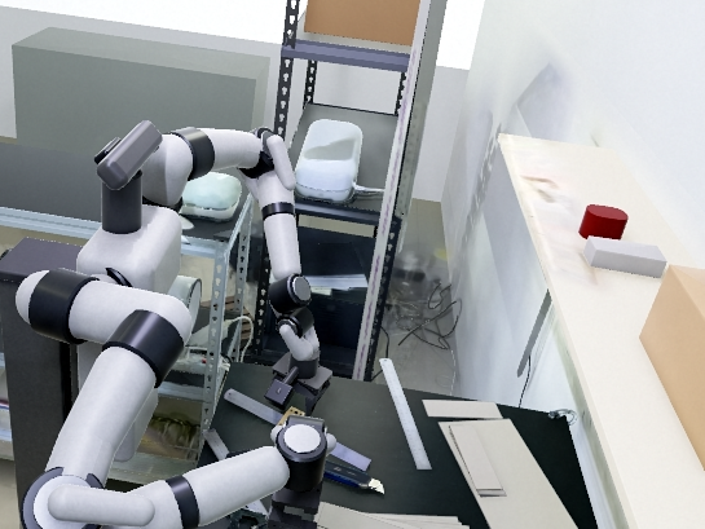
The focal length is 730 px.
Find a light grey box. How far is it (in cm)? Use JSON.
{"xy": [596, 258], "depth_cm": 110.0}
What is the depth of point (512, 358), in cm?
219.3
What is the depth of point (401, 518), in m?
1.266
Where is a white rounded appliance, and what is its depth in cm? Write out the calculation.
Pixel: (333, 162)
Endpoints: (298, 156), (358, 165)
Size in the image = √((358 - 298)² + (165 - 156)²) = 61 px
Actual size ≈ 18.2 cm
Distance = focal length × actual size / size in the image = 730 × 18.2 / 61 = 217.8 cm
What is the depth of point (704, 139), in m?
1.195
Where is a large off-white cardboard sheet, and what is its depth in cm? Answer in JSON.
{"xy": [518, 477], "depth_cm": 138.1}
